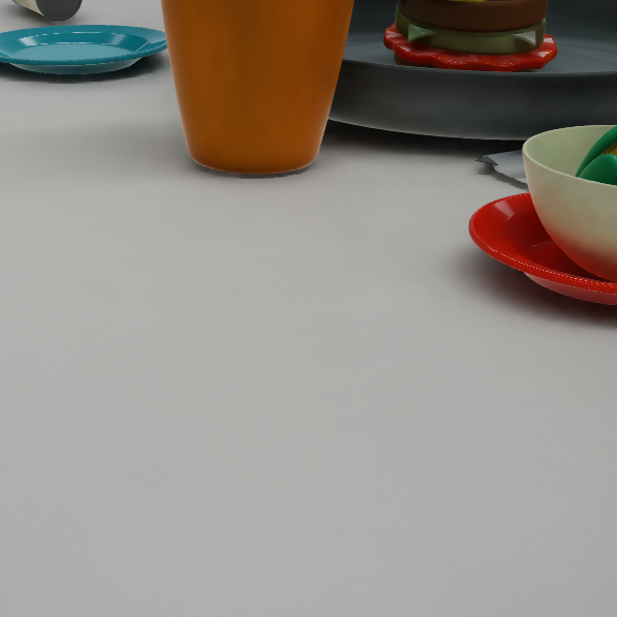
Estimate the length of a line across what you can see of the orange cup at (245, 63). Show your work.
Real size ≈ 6.6 cm
Endpoints: (169, 62), (340, 65)
Size in pixels = √((340 - 169)² + (65 - 62)²) = 171 px
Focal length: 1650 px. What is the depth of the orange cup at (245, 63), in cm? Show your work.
Distance = focal length · real size / size in pixels = 1650 · 6.6 / 171 = 63.7 cm
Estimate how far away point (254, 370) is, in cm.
46.0
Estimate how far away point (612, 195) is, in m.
0.484
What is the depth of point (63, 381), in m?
0.451
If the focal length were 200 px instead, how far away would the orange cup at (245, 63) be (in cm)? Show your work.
Distance = focal length · real size / size in pixels = 200 · 6.6 / 171 = 7.7 cm
